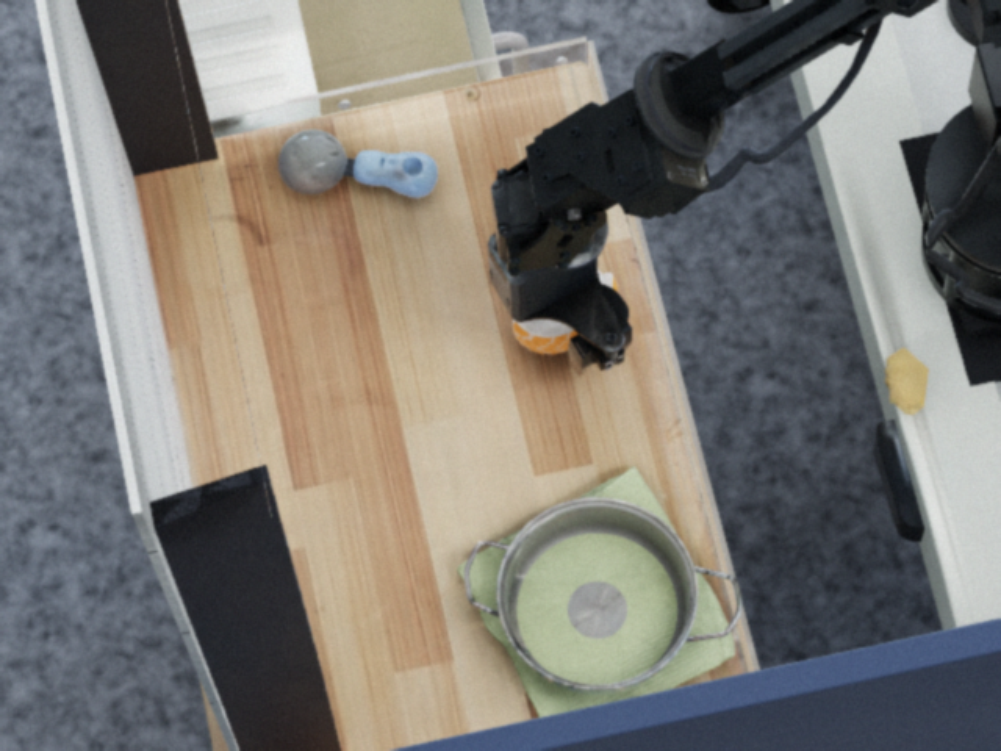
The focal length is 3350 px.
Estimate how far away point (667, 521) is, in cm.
166.3
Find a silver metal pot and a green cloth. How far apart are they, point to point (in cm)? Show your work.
Silver metal pot: at (612, 513), depth ~ 164.6 cm
Green cloth: at (604, 659), depth ~ 163.8 cm
Gap across the image ~ 7.1 cm
Depth gap = 164.6 - 163.8 = 0.8 cm
Straight-line distance = sqrt(gap across the image**2 + depth gap**2) = sqrt(7.1**2 + 0.8**2) = 7.1 cm
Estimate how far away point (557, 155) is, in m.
1.51
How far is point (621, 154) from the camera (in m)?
1.48
